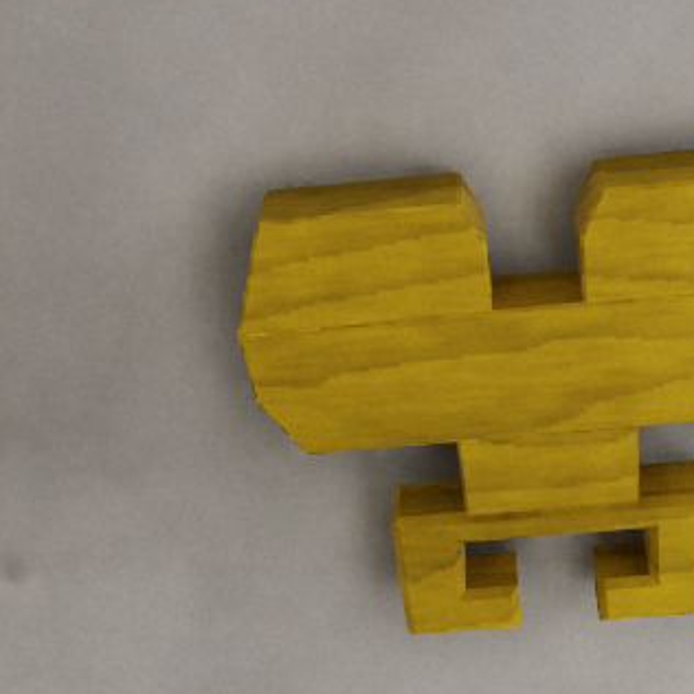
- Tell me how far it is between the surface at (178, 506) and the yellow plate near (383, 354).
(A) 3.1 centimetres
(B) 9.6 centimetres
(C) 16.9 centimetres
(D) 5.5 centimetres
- (A) 3.1 centimetres
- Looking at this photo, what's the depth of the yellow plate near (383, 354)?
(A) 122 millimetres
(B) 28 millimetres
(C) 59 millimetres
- (A) 122 millimetres
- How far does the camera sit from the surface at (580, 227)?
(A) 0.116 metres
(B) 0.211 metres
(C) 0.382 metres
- (A) 0.116 metres
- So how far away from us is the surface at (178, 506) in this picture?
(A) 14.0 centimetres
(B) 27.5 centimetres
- (A) 14.0 centimetres
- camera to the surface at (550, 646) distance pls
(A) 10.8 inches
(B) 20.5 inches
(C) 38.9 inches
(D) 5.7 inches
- (D) 5.7 inches
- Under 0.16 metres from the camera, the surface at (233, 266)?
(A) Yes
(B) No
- (A) Yes
